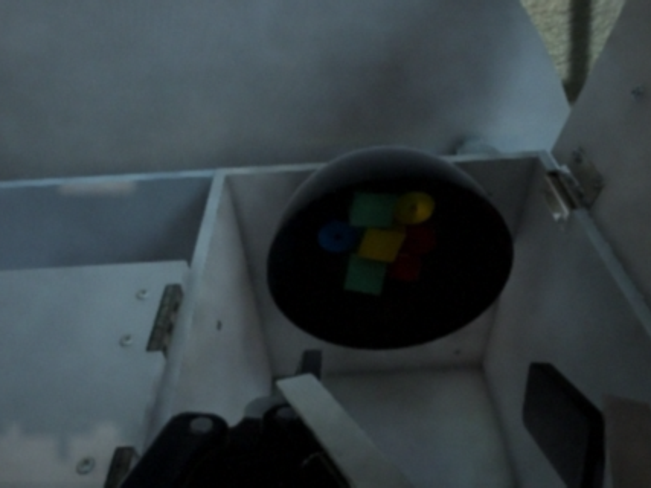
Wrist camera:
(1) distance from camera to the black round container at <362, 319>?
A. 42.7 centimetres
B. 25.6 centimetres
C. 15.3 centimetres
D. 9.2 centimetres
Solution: A.
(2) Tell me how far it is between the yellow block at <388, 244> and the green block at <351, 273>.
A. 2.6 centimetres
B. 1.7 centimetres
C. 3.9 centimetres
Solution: C.
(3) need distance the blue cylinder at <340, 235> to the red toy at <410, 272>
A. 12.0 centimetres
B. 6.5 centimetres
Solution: B.
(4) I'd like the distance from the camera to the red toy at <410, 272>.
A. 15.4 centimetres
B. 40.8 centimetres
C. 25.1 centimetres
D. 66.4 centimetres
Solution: B.
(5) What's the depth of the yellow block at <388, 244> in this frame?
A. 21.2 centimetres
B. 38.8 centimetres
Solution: B.
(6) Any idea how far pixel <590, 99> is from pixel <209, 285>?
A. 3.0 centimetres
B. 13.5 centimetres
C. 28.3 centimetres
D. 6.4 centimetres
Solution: C.
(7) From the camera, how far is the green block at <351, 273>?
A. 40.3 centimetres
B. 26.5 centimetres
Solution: A.
